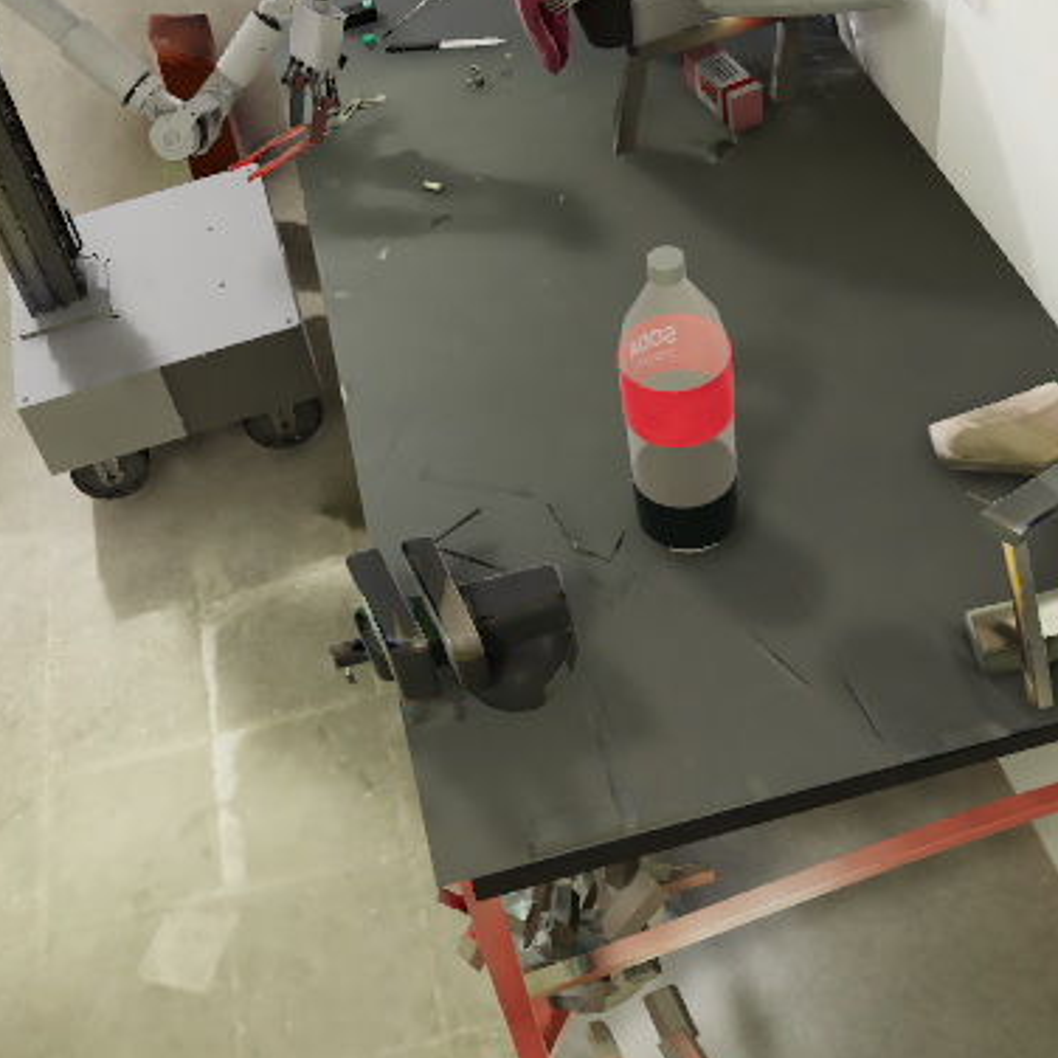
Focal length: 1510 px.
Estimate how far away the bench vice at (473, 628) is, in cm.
159.8
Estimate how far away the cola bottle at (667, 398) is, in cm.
146.9
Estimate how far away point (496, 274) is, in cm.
201.9
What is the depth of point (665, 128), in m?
2.16
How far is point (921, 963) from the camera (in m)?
2.18
